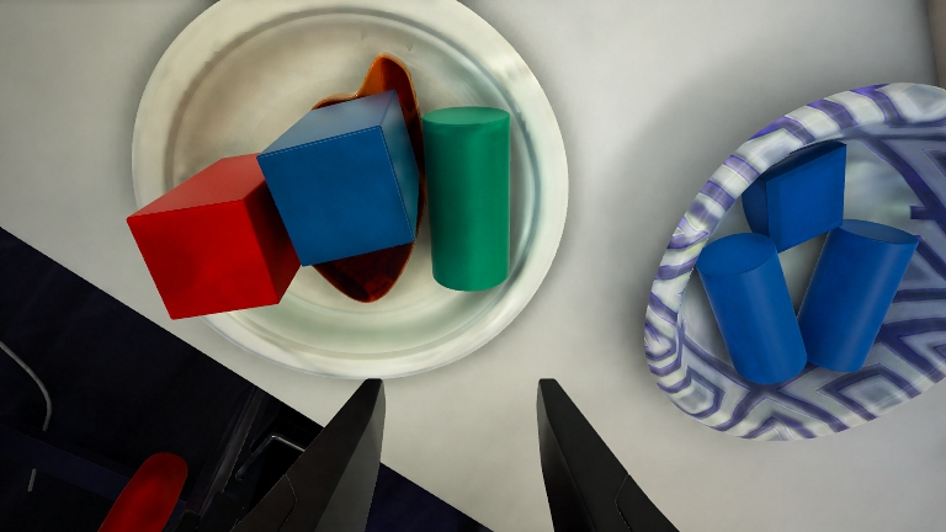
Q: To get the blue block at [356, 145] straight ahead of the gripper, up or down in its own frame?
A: Up.
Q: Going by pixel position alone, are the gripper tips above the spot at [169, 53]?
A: No.
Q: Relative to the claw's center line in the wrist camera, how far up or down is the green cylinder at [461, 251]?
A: 0.7 cm up.
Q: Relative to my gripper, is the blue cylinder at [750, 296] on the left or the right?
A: Right.
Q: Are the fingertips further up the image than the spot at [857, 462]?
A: Yes.
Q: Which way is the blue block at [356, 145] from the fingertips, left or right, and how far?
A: 2.4 cm left.
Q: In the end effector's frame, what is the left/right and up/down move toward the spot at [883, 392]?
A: 18.1 cm right; 6.8 cm down.
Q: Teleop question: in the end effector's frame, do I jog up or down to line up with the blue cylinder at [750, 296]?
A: Down.
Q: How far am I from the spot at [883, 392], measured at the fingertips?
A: ~20.5 cm.
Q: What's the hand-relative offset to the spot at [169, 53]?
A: 9.1 cm left; 6.9 cm up; 7.6 cm forward.
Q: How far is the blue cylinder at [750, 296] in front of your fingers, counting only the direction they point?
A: ~6.9 cm.
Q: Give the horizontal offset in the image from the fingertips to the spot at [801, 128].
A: 10.9 cm right.
